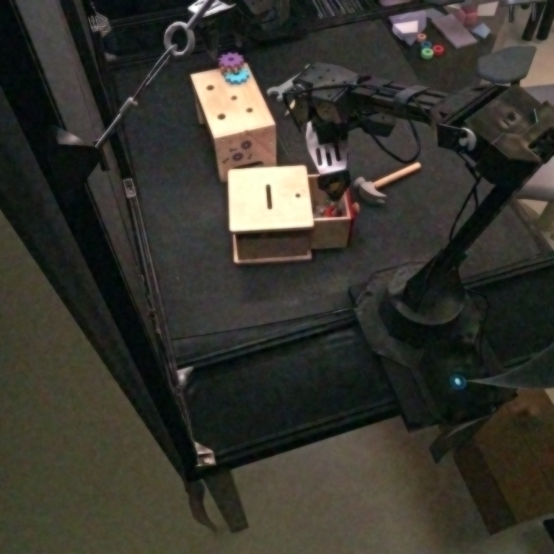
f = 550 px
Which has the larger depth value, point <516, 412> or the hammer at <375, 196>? point <516, 412>
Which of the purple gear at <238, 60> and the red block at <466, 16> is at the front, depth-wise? purple gear
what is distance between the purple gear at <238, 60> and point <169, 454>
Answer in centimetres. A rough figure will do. 81
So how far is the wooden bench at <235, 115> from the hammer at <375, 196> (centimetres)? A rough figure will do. 32
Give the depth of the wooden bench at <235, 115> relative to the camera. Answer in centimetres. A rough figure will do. 109
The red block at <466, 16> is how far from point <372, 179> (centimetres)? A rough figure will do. 106
